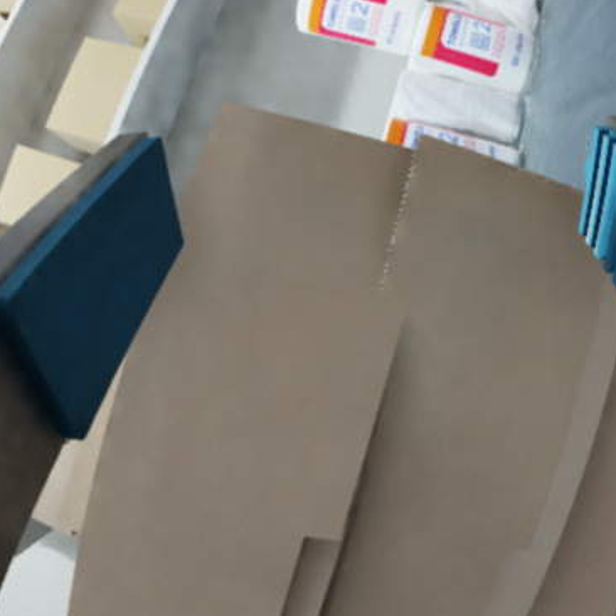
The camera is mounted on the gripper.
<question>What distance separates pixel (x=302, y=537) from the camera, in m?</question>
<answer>about 0.114 m</answer>
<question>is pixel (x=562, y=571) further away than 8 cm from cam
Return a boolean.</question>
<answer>true</answer>
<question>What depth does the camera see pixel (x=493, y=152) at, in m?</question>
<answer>about 0.614 m</answer>
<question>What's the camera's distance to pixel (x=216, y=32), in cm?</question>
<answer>about 114.6 cm</answer>
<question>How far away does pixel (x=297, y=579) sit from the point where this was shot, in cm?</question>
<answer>about 11.6 cm</answer>
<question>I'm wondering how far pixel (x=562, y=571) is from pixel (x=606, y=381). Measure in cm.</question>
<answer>about 6.7 cm</answer>
